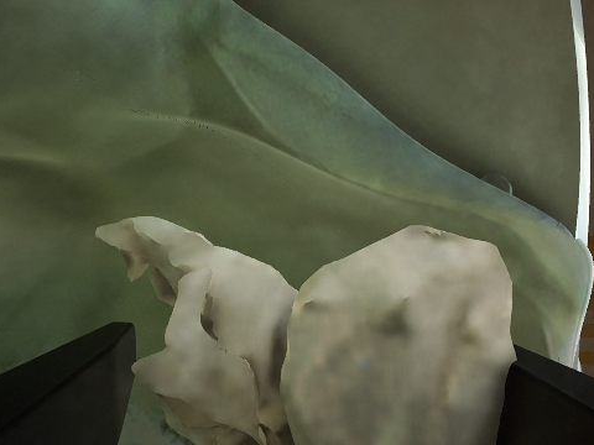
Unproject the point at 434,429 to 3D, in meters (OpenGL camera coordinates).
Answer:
(0.018, -0.027, -0.074)

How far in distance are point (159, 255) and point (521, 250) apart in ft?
0.326

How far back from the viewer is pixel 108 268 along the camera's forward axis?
261 millimetres

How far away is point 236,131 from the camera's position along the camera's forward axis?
143 millimetres

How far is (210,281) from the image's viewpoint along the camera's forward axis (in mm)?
84

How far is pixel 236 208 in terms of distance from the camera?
0.206 meters

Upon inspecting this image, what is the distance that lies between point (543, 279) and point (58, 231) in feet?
0.662

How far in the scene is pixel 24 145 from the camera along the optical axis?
0.619 ft

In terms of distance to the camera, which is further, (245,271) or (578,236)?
(578,236)

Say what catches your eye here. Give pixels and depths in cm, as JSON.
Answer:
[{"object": "crumpled napkin", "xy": [437, 313], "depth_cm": 7.1}]

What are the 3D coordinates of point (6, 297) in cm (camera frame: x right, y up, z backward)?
(-12.4, -3.2, -23.3)

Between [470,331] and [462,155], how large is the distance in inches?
3.54

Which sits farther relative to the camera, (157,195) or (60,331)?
(60,331)

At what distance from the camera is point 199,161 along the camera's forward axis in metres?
0.195

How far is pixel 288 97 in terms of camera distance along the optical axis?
136mm

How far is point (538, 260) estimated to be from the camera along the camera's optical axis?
0.486 ft

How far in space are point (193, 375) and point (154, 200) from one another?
0.161m

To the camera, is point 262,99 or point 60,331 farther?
point 60,331
